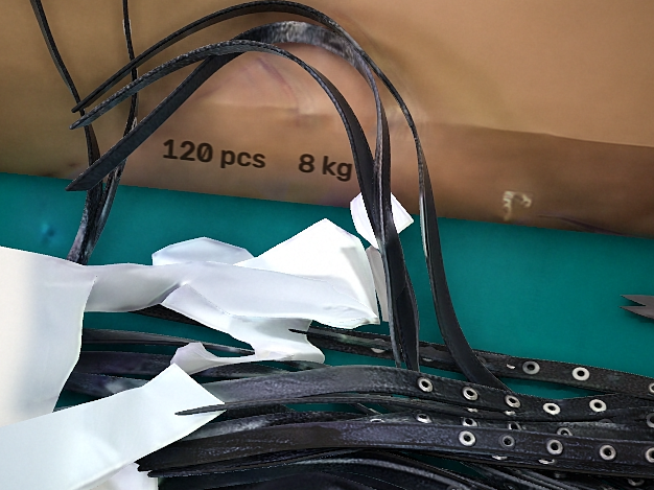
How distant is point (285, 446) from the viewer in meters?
1.457

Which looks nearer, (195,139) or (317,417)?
(317,417)

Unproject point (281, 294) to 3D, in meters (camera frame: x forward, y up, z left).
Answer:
(1.554, -0.030, 0.027)

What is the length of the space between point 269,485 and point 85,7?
12.56 inches

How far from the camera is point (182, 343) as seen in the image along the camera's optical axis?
5.046ft

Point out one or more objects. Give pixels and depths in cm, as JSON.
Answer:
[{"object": "thread snips", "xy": [652, 307], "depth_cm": 160.9}, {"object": "straight black eyelet strap", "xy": [372, 344], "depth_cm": 156.5}]

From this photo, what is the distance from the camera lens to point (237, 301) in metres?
1.557

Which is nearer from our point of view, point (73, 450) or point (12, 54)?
point (73, 450)

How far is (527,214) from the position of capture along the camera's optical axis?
64.76 inches

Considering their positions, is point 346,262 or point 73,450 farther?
point 346,262

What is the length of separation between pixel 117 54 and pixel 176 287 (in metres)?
0.150

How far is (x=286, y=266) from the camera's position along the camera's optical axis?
157.0 cm

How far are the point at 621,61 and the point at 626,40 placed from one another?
14mm

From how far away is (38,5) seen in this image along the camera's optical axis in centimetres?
152.7

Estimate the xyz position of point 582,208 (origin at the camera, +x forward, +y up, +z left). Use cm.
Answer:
(163.4, 2.3, -16.3)

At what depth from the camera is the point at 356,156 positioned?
151.5 centimetres

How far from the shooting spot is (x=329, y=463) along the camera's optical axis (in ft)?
4.839

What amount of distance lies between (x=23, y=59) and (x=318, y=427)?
30.5 centimetres
